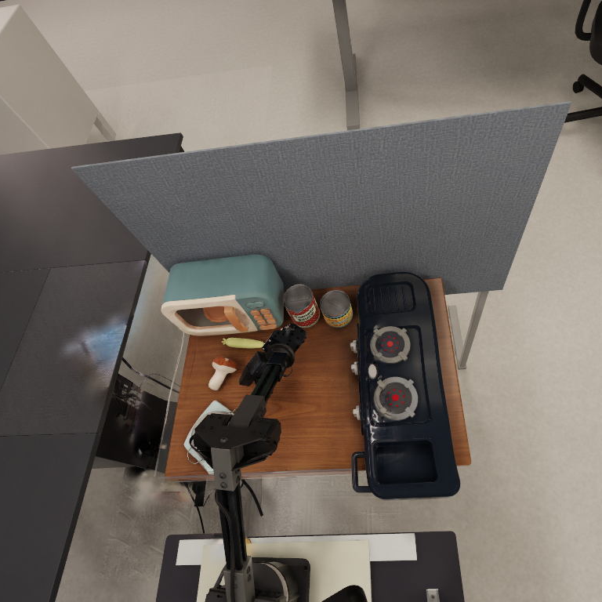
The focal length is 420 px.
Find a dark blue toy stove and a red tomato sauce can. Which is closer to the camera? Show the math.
Dark blue toy stove: pixel (396, 444), depth ≈ 77.6 cm
Red tomato sauce can: pixel (299, 313), depth ≈ 88.3 cm
Depths: 77.6 < 88.3
Closer to the camera: dark blue toy stove
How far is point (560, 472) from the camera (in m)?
1.337
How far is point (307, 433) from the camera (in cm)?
82.9
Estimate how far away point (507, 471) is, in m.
1.358
